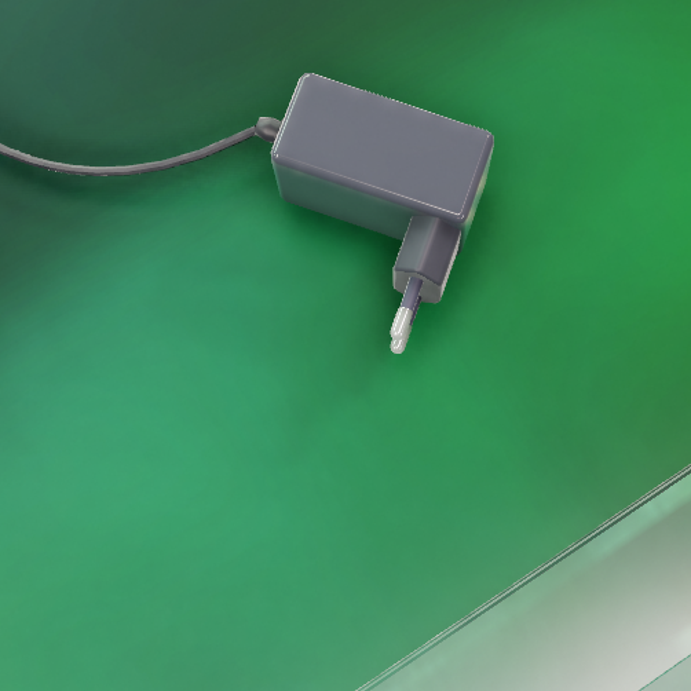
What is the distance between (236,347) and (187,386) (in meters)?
0.017

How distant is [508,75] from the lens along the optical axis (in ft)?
1.376

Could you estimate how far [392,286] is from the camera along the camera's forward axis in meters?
0.408

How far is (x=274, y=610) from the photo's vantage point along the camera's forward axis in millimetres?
392

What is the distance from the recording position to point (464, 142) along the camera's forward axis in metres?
0.374

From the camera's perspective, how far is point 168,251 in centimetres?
41.2

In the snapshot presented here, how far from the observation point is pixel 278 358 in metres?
0.405

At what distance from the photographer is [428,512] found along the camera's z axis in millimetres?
396

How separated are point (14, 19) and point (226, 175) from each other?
3.15 inches

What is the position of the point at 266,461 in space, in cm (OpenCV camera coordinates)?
(-2.1, 3.1, 40.0)

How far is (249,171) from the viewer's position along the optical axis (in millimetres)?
416

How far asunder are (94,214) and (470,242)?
107 millimetres

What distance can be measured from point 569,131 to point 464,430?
0.092m

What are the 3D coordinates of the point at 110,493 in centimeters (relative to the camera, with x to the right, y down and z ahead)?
(-6.3, 4.0, 39.9)

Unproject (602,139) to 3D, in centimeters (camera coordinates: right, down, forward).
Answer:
(7.4, -5.9, 41.5)

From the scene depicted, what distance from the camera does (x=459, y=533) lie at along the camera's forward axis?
394mm

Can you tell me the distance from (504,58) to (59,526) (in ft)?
0.597

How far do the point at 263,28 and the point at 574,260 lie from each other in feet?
0.375
